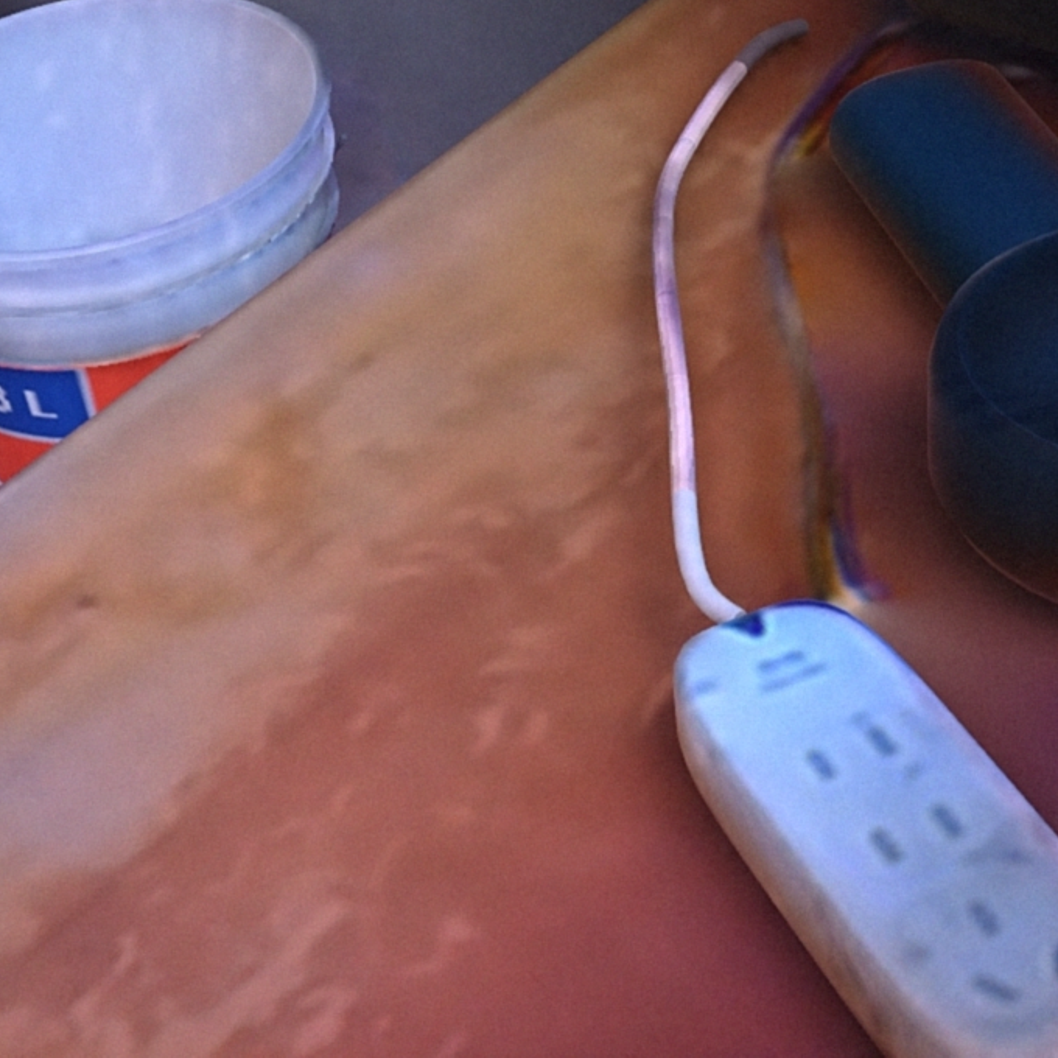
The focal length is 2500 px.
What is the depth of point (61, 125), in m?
1.644
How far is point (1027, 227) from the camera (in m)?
0.581
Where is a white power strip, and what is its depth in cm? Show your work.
Location: (971, 934)
Edge pixels: (799, 938), (1009, 781)
Apparent span = √((1009 - 799)² + (938 - 781)²) = 262 px
Physical span ≈ 4.8 cm
Distance = focal length · physical span / apparent span = 2500 · 4.8 / 262 = 45.8 cm
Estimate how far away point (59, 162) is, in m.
1.658
